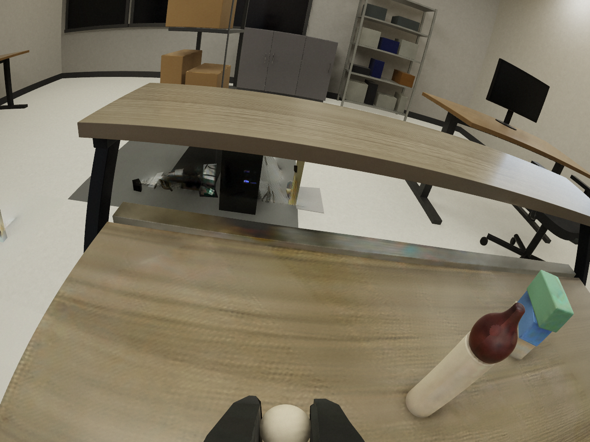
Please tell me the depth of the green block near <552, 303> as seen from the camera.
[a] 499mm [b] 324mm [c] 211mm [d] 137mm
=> c
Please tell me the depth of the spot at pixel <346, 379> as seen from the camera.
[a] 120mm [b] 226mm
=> b
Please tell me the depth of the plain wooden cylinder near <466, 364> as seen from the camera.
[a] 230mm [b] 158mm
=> b
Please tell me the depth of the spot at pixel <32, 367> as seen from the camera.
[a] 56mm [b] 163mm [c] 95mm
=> b
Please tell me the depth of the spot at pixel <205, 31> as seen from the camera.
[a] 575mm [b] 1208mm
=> b
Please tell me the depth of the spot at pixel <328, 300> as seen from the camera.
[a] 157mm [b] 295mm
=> b
